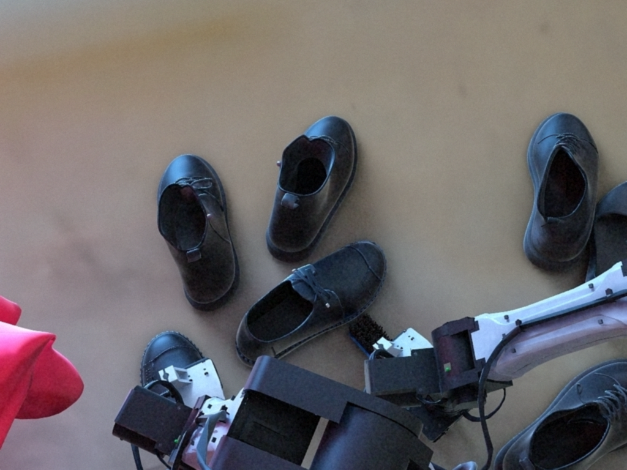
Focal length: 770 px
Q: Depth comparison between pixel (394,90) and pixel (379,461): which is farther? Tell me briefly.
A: Pixel (394,90) sits farther back.
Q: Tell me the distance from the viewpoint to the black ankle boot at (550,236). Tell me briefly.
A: The camera is 1.08m from the black ankle boot at (550,236).
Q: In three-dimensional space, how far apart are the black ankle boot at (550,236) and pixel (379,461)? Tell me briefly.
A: I'd say 0.66m.
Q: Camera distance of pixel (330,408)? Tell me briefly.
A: I'd say 0.52m.
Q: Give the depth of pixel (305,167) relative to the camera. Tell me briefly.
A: 1.19m or so.
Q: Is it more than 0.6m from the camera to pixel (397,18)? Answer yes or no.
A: Yes
